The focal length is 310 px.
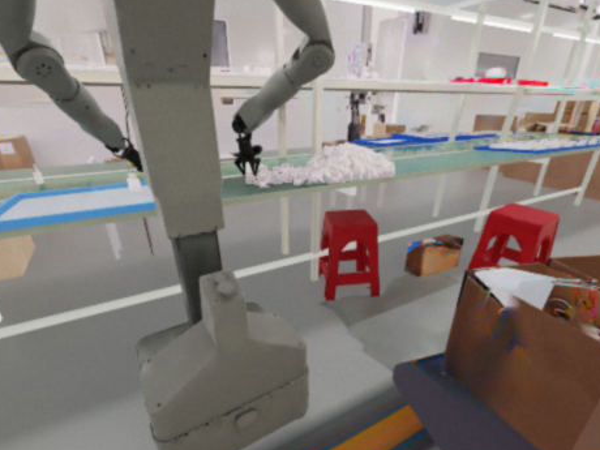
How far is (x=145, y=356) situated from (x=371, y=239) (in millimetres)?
1218

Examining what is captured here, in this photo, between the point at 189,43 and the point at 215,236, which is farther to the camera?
the point at 215,236

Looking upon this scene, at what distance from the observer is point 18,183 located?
148.5 centimetres

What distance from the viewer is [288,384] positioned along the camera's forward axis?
37.92 inches

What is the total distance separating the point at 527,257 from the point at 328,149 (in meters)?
1.264

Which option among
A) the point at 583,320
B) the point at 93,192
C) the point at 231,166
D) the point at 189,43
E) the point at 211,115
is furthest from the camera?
the point at 231,166

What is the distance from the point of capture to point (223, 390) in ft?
2.746

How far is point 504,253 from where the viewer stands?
2.085m

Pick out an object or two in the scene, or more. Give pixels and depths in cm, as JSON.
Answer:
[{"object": "brown box", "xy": [578, 401], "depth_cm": 73.0}, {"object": "blue tray", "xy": [9, 213], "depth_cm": 103.0}, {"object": "red stool", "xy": [355, 226], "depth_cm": 170.1}]

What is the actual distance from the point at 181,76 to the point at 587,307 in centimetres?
130.9

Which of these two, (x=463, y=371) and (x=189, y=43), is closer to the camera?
(x=189, y=43)

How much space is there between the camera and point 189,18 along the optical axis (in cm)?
68.5

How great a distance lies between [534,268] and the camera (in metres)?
1.048

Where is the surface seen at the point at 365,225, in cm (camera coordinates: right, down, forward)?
(35.6, 0.8, 170.7)

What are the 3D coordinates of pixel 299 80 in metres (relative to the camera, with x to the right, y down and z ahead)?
(-0.003, -0.501, 1.157)

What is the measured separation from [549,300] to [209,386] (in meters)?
1.121

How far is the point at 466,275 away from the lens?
99.4 cm

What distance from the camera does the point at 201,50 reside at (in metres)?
0.744
